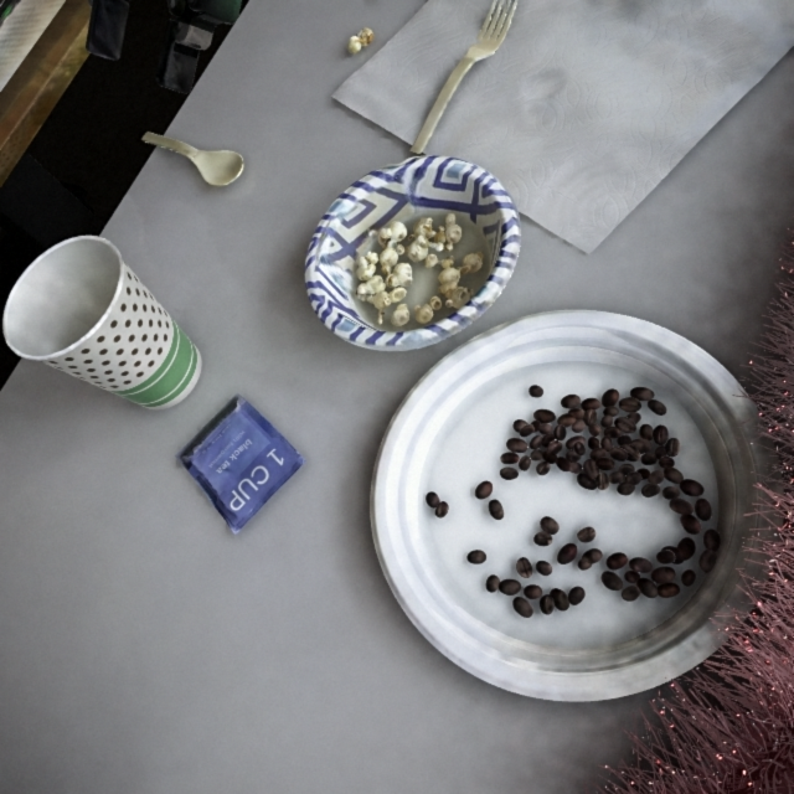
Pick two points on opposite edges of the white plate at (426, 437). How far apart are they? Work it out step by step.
True span ≈ 21.9 cm
Edges: (576, 310), (576, 700)
Span in the image = 700 − 310 = 390 px
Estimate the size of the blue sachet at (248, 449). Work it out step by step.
True span ≈ 6.5 cm
Edges: (206, 494), (272, 426)
Span in the image = √((272 − 206)² + (494 − 426)²) = 95 px
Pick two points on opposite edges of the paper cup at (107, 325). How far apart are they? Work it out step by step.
True span ≈ 7.9 cm
Edges: (86, 380), (131, 269)
Span in the image = √((131 − 86)² + (380 − 269)²) = 120 px
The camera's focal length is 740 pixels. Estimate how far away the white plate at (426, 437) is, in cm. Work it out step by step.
Distance from the camera = focal length × true span / span in the image = 740 × 21.9 / 390 = 41.6 cm
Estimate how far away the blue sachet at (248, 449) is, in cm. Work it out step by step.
Distance from the camera = focal length × true span / span in the image = 740 × 6.5 / 95 = 50.6 cm
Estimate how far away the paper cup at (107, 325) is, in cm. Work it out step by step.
Distance from the camera = focal length × true span / span in the image = 740 × 7.9 / 120 = 48.7 cm
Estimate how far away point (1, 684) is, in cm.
50.0
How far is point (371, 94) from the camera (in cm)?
61.2
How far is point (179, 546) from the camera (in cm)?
50.0
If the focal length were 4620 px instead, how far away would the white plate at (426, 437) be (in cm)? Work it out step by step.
Distance from the camera = focal length × true span / span in the image = 4620 × 21.9 / 390 = 259.4 cm
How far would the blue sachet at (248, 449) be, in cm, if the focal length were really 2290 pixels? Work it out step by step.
Distance from the camera = focal length × true span / span in the image = 2290 × 6.5 / 95 = 156.7 cm
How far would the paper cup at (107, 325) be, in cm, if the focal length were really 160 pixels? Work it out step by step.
Distance from the camera = focal length × true span / span in the image = 160 × 7.9 / 120 = 10.5 cm
